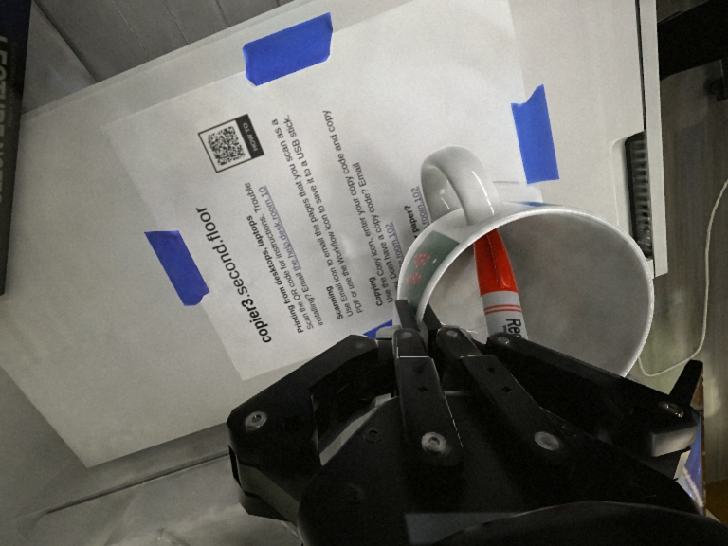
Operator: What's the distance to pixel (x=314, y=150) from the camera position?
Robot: 22.5cm.
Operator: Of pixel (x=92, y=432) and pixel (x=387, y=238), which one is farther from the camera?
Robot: Pixel (x=92, y=432).
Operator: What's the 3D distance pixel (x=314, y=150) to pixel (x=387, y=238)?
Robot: 8.3cm.
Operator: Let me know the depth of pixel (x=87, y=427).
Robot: 28.6cm.
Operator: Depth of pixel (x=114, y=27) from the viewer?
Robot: 25.8cm.
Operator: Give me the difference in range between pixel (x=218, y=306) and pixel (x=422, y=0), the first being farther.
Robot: 5.6cm.
